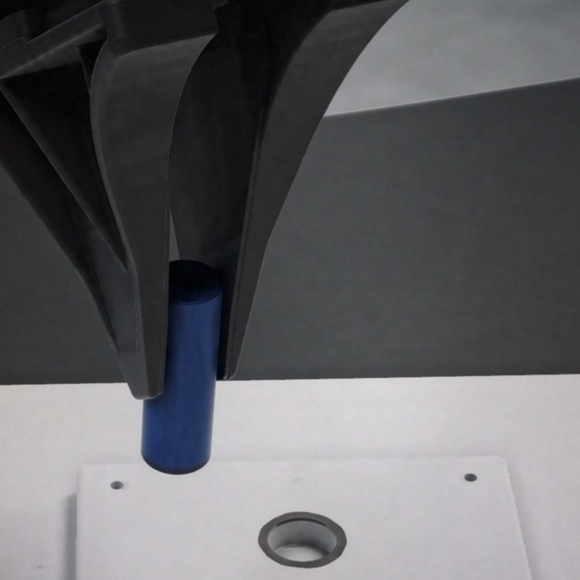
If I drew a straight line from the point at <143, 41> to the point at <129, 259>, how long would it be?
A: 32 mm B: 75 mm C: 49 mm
B
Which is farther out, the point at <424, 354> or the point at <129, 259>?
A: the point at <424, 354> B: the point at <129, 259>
A
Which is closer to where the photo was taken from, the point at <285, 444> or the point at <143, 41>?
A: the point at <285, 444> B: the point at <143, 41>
B
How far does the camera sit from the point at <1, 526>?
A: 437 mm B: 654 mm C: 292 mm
B
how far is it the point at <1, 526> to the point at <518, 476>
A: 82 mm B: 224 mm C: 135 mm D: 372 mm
C
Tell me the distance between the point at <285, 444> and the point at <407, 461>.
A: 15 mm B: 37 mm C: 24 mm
B
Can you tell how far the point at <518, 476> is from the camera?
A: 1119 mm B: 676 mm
B
